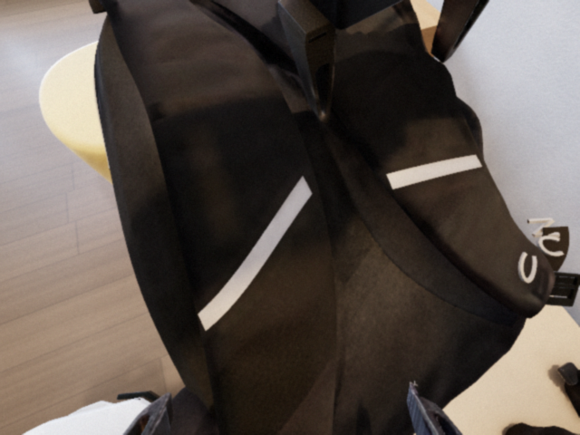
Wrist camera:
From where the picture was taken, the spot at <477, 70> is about 347 millimetres away.
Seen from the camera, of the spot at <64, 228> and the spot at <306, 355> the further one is the spot at <64, 228>.
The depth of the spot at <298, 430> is 135 millimetres.
